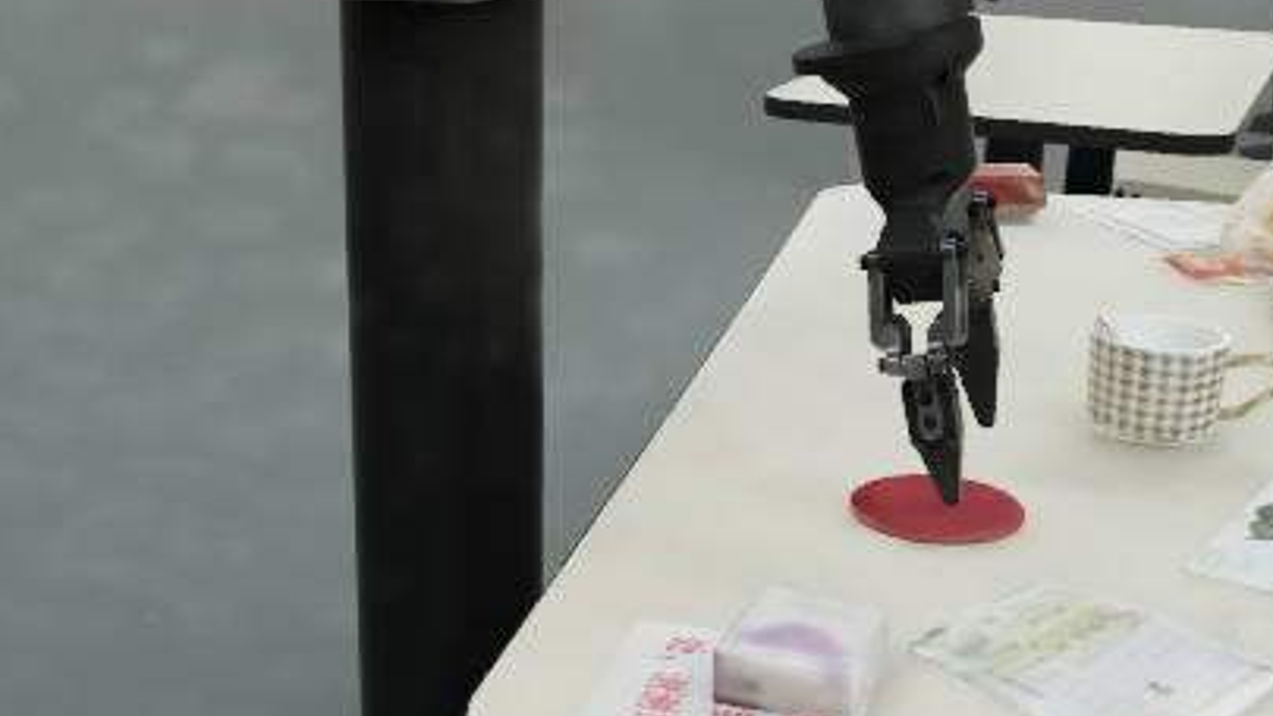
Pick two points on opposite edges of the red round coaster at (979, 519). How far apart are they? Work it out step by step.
Actual size ≈ 8.9 cm
Edge pixels: (849, 502), (1024, 518)
Apparent size = √((1024 − 849)² + (518 − 502)²) = 176 px
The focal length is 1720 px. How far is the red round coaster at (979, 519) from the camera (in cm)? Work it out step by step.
Depth = focal length × actual size / apparent size = 1720 × 8.9 / 176 = 87.0 cm
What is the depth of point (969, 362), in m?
0.800
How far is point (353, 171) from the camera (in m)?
1.085
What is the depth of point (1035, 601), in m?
0.776
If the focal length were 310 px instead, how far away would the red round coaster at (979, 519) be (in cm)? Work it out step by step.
Depth = focal length × actual size / apparent size = 310 × 8.9 / 176 = 15.7 cm
